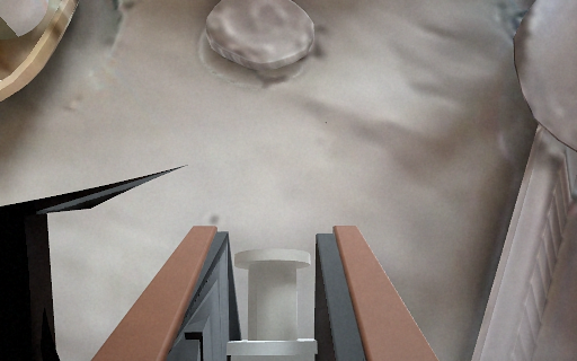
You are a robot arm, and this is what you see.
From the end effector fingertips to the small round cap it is 90 millimetres.
